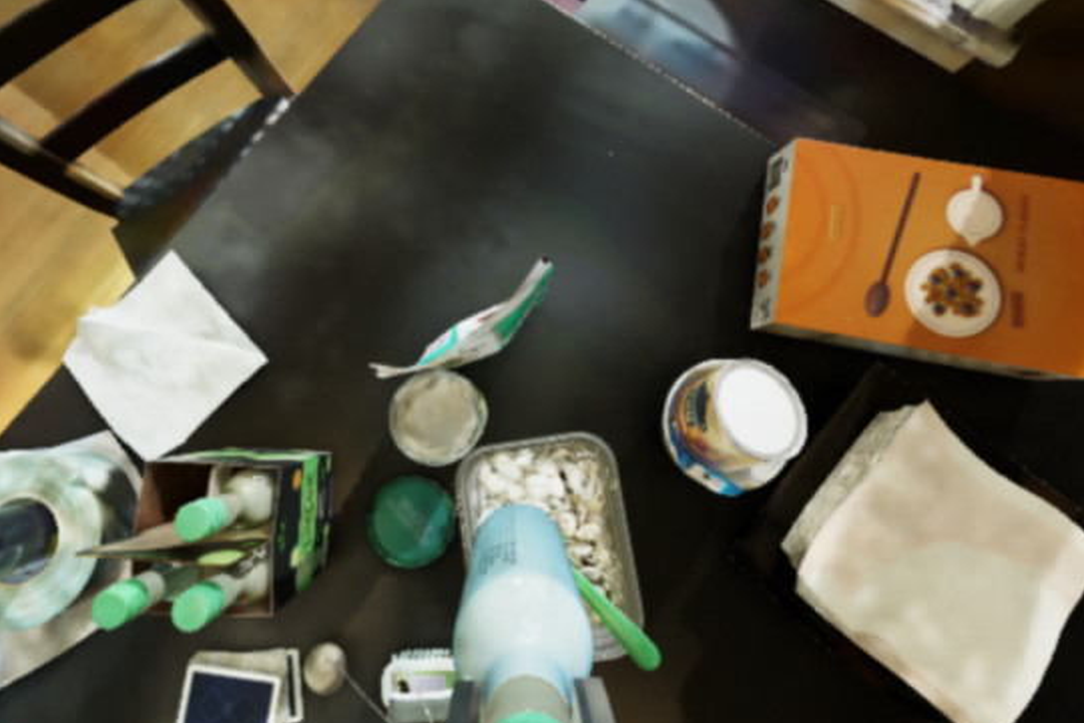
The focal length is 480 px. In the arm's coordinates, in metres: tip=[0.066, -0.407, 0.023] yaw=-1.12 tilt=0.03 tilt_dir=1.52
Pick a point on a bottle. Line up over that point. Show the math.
Bottle: pixel (536, 651)
Spot straight below the gripper: (527, 706)
Error right in the image ≈ 0.003 m
Error up in the image ≈ 0.009 m
Image right, in the arm's axes = (cos(yaw), sin(yaw)) = (cos(-1.12), sin(-1.12)) = (0.436, -0.900)
Image up, in the arm's axes = (-sin(yaw), cos(yaw)) = (0.900, 0.436)
Move = error right * image right + error up * image up = 0.003 * (0.436, -0.900) + 0.009 * (0.900, 0.436) = (0.009, 0.001) m
Goal = tip + move = (0.066, -0.407) + (0.009, 0.001) = (0.075, -0.406) m
Length of the move = sqrt(0.009^2 + 0.001^2) = 0.009 m
Already lined up (within 0.02 m)? 0.009 < 0.02, so yes
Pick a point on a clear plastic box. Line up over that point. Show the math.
Clear plastic box: pixel (629, 589)
Spot straight below the gripper: (527, 706)
Error right in the image ≈ 0.090 m
Error up in the image ≈ -0.082 m, after correcting for the viewing angle (in raw pixels, the point is above the landing spot)
Image right, in the arm's axes = (cos(yaw), sin(yaw)) = (cos(-1.12), sin(-1.12)) = (0.436, -0.900)
Image up, in the arm's axes = (-sin(yaw), cos(yaw)) = (0.900, 0.436)
Move = error right * image right + error up * image up = 0.090 * (0.436, -0.900) + (-0.082) * (0.900, 0.436) = (-0.035, -0.117) m
Goal = tip + move = (0.066, -0.407) + (-0.035, -0.117) = (0.031, -0.524) m
Length of the move = sqrt((-0.035)^2 + (-0.117)^2) = 0.122 m
Already lined up (within 0.02 m)? 0.122 >= 0.02, so no
